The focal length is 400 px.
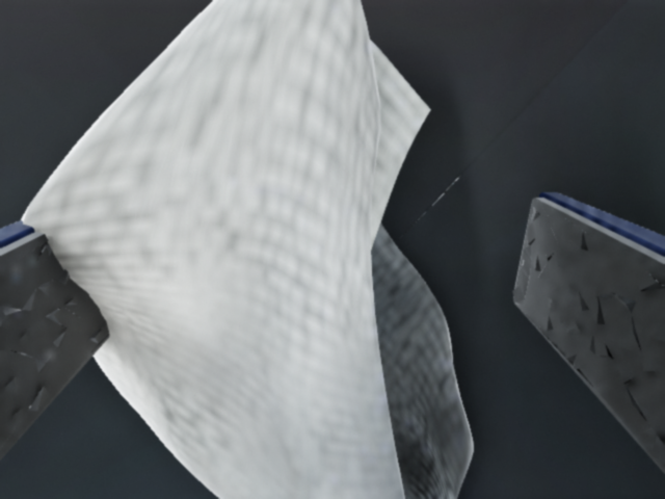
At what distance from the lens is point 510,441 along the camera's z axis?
11.9 centimetres

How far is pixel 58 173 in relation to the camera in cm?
6.3

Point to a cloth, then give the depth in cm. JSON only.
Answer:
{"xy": [344, 367], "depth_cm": 6.0}

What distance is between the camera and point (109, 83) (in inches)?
5.67

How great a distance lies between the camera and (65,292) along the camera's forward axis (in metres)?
0.067

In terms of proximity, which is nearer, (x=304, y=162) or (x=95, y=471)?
(x=304, y=162)

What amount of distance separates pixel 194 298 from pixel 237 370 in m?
0.013

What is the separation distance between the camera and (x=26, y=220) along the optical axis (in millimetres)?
63

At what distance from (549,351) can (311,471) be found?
0.304ft

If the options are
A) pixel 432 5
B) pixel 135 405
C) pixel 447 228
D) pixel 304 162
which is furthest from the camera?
pixel 432 5

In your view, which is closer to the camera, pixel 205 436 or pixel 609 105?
pixel 205 436

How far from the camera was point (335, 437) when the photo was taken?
0.062 m

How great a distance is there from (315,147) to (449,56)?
0.116 metres

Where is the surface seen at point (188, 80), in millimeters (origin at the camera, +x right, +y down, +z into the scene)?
(-22, -26, 63)

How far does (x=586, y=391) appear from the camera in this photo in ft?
0.396

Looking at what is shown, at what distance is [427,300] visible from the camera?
0.122 metres

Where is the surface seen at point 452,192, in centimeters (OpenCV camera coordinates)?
(4.1, -1.9, 13.7)

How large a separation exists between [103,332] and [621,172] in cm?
15.9
